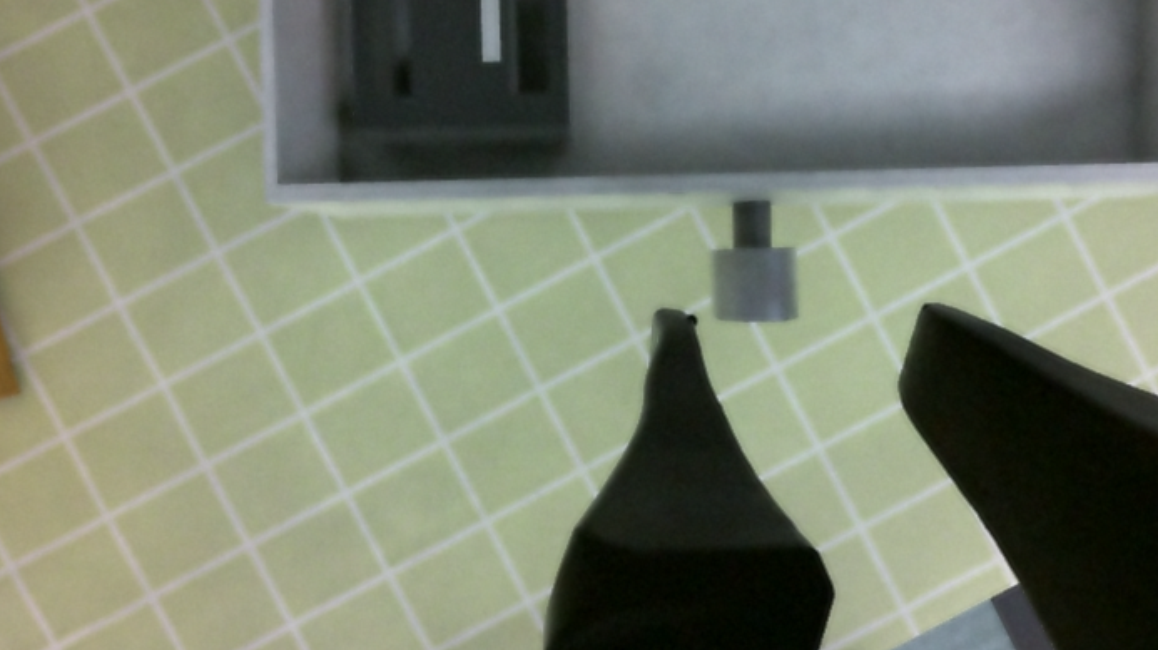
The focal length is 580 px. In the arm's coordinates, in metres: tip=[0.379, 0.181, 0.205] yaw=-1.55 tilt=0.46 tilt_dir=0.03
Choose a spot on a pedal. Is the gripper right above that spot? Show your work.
Pedal: at (465, 17)
Spot straight below the gripper: (679, 299)
Offset right in the picture ~ -0.070 m
Offset up in the picture ~ 0.076 m
Picture right, in the arm's axes = (cos(yaw), sin(yaw)) = (cos(-1.55), sin(-1.55)) = (0.021, -1.000)
Picture up, in the arm's axes = (-sin(yaw), cos(yaw)) = (1.000, 0.021)
Move = offset right * picture right + offset up * picture up = -0.070 * (0.021, -1.000) + 0.076 * (1.000, 0.021) = (0.075, 0.072) m
Goal = tip + move = (0.379, 0.181) + (0.075, 0.072) = (0.454, 0.253) m
Length of the move = sqrt(0.075**2 + 0.072**2) = 0.104 m
Lined up (within 0.02 m)? 0.104 >= 0.02, so no
